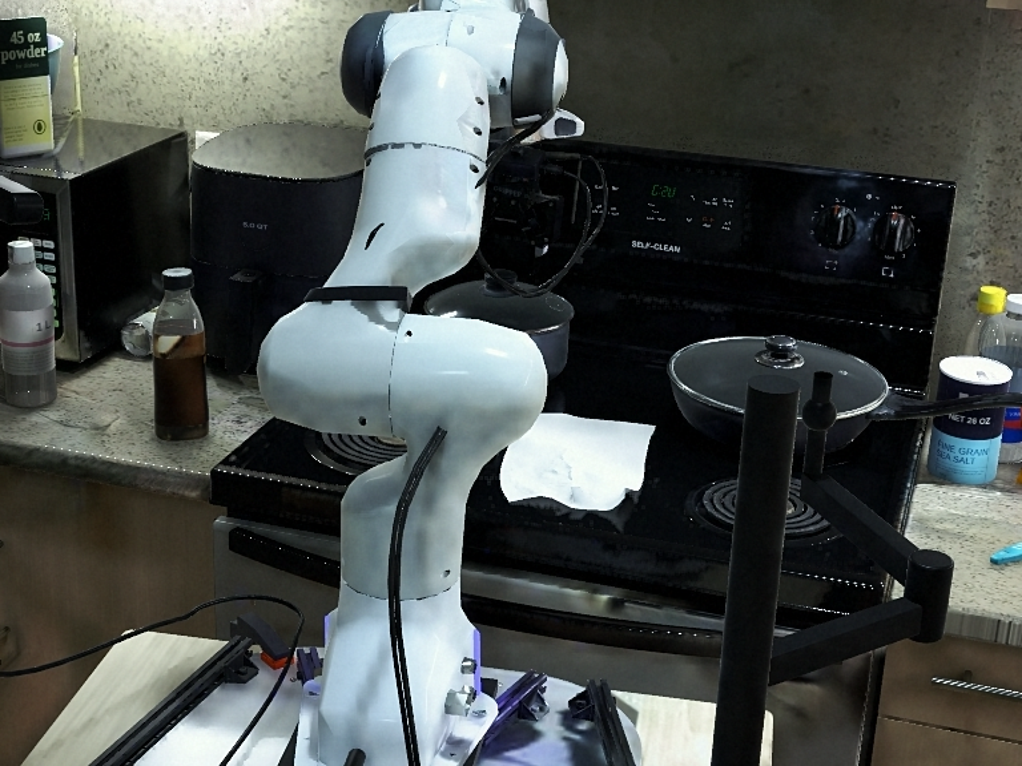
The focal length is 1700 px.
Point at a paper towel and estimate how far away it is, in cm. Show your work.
Location: (556, 451)
Edges: (505, 453), (643, 469)
Span in the image = √((643 − 505)² + (469 − 453)²) = 139 px
Physical span ≈ 16.5 cm
Depth = focal length × physical span / span in the image = 1700 × 16.5 / 139 = 201.8 cm
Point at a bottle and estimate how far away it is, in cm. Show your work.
Location: (177, 311)
Edges: (153, 366), (206, 364)
Span in the image = √((206 − 153)² + (366 − 364)²) = 53 px
Physical span ≈ 6.5 cm
Depth = focal length × physical span / span in the image = 1700 × 6.5 / 53 = 208.5 cm
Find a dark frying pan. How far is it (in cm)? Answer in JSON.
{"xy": [843, 430], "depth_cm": 198.9}
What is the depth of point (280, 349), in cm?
145.8
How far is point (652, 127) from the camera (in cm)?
235.8
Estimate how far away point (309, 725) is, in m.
1.555
